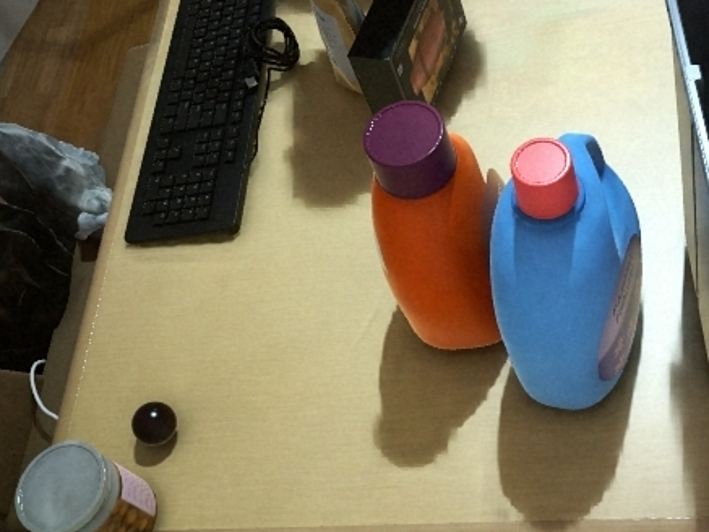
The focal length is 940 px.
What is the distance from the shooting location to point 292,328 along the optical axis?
105.7 cm

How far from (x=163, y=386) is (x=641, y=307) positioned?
52.9 centimetres

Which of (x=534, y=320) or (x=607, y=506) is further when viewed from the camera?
(x=607, y=506)

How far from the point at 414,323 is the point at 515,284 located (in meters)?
0.20

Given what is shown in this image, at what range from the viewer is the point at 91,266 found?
1305 mm

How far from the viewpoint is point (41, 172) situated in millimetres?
1319

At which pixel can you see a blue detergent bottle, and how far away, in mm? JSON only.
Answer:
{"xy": [567, 263], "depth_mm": 732}

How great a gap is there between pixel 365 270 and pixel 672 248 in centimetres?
34.0

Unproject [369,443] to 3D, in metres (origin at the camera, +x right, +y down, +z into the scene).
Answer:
(0.016, 0.181, 0.960)

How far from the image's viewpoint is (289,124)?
1212 millimetres

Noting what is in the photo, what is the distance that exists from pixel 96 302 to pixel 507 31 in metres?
0.61

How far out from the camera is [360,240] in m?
1.09

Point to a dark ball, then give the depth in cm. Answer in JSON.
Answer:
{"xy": [154, 420], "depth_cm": 99.9}

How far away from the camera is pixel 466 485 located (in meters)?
0.91

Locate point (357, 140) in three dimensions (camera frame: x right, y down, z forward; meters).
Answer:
(0.005, -0.156, 1.166)

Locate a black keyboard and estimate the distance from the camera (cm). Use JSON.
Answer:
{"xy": [205, 143], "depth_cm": 121.0}

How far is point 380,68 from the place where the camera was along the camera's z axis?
3.401ft

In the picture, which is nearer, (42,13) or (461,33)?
(461,33)

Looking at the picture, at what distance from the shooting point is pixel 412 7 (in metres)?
1.05

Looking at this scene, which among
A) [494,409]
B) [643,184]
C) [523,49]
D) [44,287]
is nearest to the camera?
[494,409]
